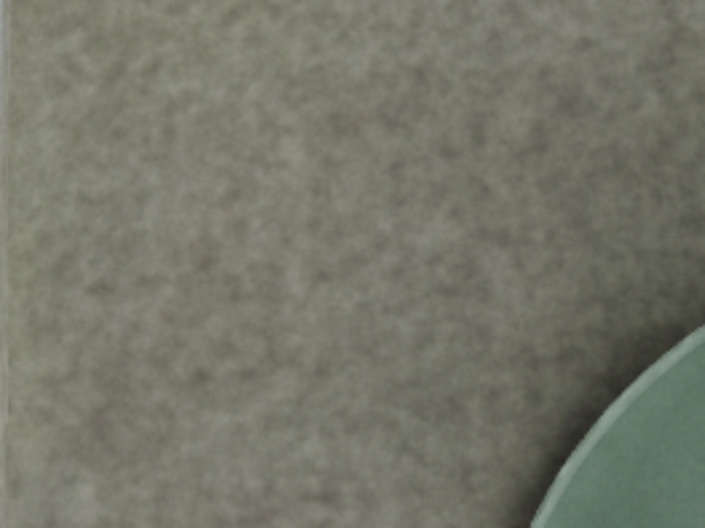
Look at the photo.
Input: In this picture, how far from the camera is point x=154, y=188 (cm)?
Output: Point x=154, y=188 sits about 14.1 centimetres away.
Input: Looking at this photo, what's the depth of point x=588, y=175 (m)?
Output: Somewhere near 0.145 metres.
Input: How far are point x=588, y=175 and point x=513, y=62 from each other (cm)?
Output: ~2.6 centimetres
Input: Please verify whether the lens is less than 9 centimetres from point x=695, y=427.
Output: nope
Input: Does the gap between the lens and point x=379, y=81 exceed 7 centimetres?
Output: yep
